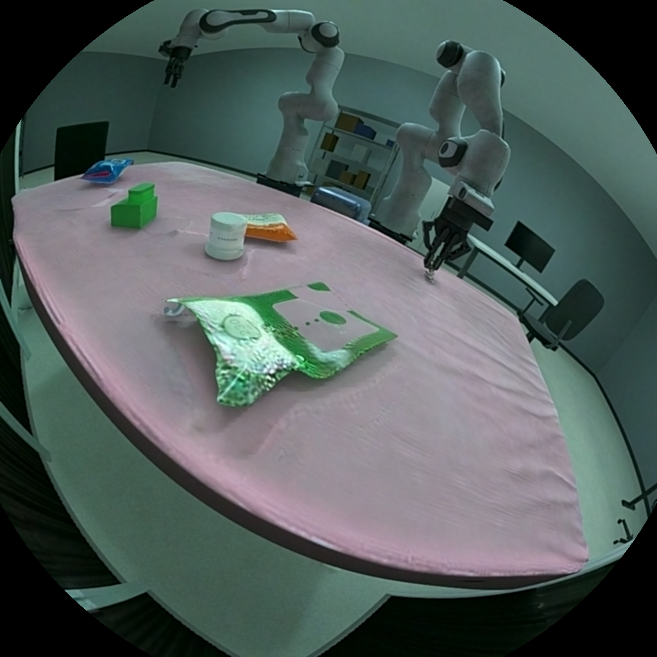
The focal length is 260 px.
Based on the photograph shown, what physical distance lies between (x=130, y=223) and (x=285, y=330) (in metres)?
0.315

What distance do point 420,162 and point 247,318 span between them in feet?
2.629

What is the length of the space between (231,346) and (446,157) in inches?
22.09

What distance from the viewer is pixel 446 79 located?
45.4 centimetres

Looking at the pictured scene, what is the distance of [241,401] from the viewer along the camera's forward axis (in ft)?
0.457

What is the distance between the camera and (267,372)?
16.7 cm

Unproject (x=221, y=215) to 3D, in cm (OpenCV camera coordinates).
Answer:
(-14.0, -14.9, 29.4)

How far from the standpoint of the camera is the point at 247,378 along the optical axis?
15.2 cm

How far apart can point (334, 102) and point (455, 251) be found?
0.712 m

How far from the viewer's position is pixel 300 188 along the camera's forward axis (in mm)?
967

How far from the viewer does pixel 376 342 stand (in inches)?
9.82

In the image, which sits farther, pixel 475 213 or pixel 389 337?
pixel 475 213

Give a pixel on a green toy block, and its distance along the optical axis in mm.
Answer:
(130, 215), 281 mm

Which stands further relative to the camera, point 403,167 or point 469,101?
point 403,167

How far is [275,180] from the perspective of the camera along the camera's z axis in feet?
2.860

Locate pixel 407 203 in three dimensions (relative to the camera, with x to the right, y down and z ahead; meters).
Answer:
(0.254, -0.405, 0.734)

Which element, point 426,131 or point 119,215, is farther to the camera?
point 426,131

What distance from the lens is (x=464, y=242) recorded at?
495 millimetres
